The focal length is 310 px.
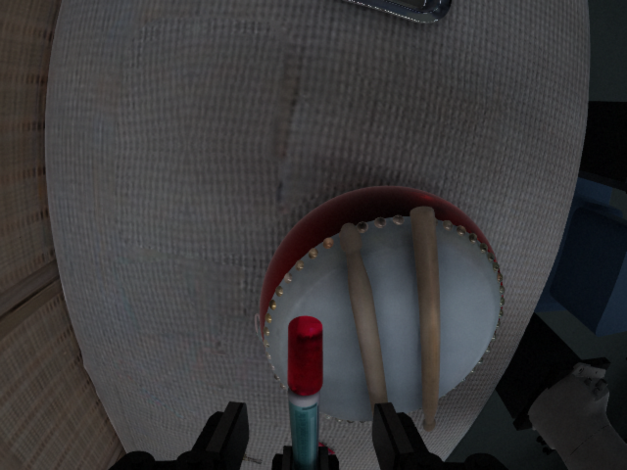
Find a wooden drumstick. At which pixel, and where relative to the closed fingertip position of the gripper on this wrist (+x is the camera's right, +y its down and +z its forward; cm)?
[432,325], offset (8.6, -1.7, 8.8)

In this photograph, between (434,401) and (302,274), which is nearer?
(302,274)

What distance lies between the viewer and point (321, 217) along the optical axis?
0.239 meters

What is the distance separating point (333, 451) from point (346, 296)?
433 mm

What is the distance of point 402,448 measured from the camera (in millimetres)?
85

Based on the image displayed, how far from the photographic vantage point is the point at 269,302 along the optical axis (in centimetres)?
23.0

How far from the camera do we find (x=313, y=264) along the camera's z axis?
0.213 metres

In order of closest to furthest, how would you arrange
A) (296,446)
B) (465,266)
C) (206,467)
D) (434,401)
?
(206,467) → (296,446) → (465,266) → (434,401)

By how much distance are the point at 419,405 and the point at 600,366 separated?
53.3 centimetres

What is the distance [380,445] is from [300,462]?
9.6 cm

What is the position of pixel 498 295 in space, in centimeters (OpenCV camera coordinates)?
(15.7, 5.1, 23.0)

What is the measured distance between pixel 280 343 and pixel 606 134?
610 mm

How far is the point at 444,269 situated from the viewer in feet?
0.687

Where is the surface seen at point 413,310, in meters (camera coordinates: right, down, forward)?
(0.075, 0.057, 0.220)

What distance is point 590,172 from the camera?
0.398 metres

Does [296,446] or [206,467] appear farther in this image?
[296,446]

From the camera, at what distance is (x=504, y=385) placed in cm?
54.1

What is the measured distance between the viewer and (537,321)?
0.606 metres
